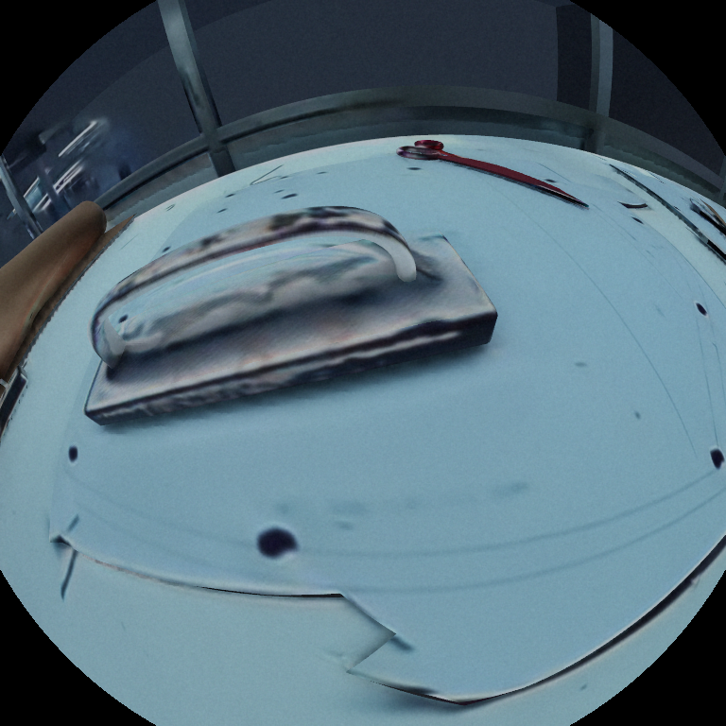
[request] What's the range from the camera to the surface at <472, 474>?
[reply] 10.4 cm.
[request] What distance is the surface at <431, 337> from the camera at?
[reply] 12.4 cm.
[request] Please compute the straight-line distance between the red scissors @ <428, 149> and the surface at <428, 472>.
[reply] 44.1 cm.
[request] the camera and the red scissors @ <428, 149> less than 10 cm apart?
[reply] No.
